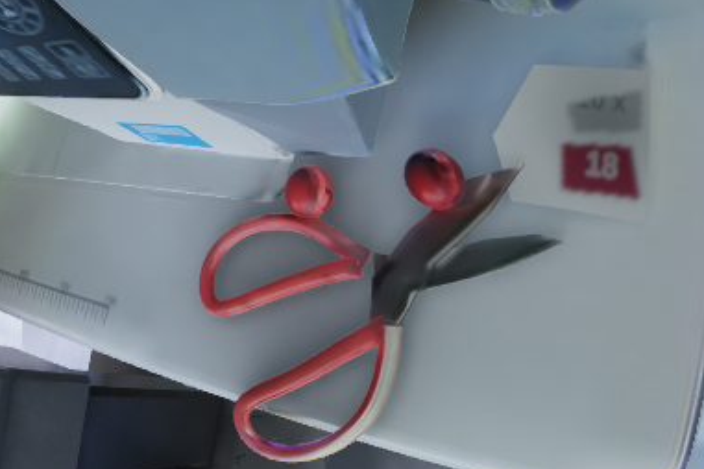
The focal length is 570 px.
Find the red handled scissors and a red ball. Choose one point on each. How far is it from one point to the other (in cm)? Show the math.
Red handled scissors: pixel (431, 261), depth ≈ 26.8 cm
Red ball: pixel (442, 180), depth ≈ 25.5 cm
Difference across the image ≈ 3.7 cm
Depth difference = 26.8 - 25.5 = 1.3 cm
Total distance = √(difference across the image² + depth difference²) = √(3.7² + 1.3²) = 3.9 cm
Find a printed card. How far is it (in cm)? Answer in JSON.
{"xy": [551, 122], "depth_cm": 25.8}
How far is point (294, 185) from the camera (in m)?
0.293
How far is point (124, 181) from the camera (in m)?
0.379
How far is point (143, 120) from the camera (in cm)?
31.5
